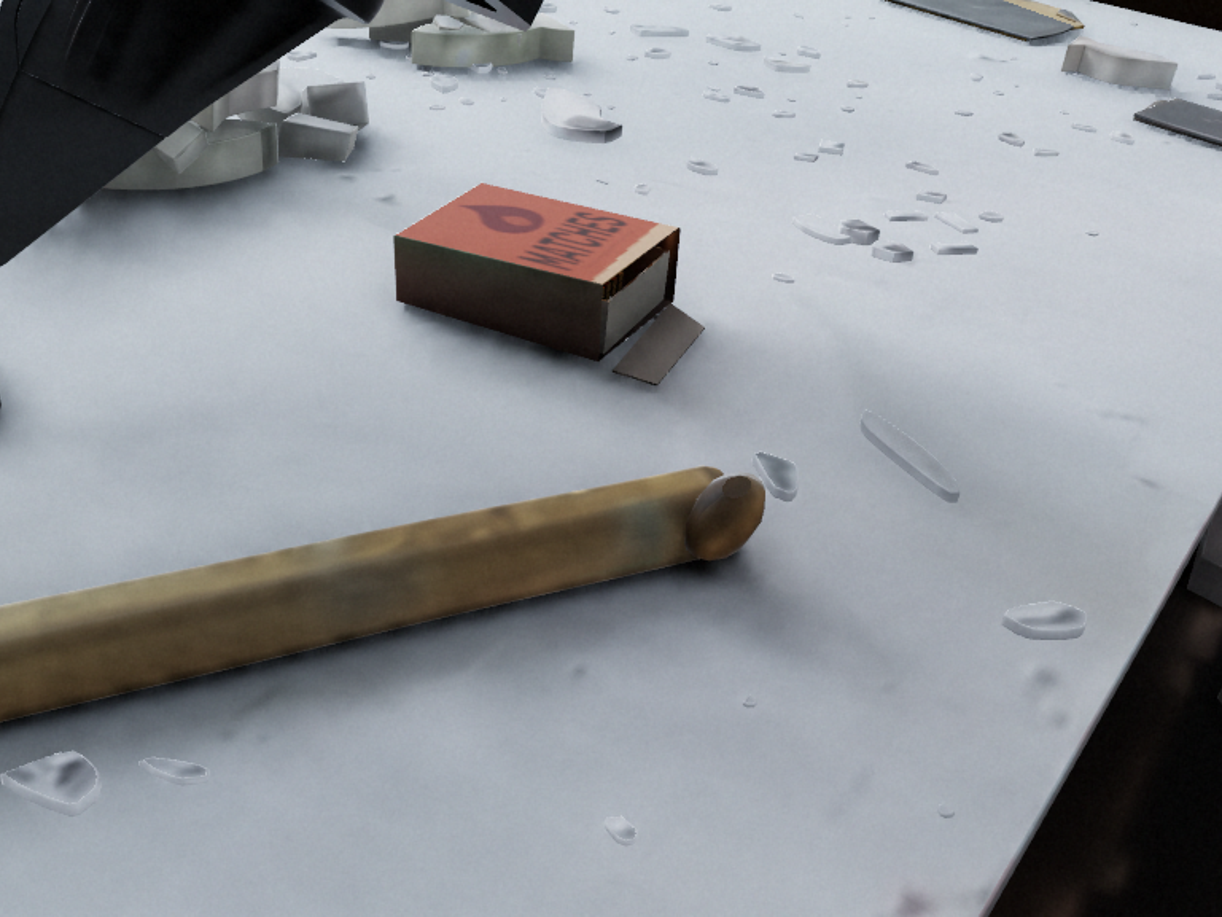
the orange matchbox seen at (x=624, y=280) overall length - 6.7 cm
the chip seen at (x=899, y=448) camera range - 26.6 cm
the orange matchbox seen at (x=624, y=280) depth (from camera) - 31.6 cm
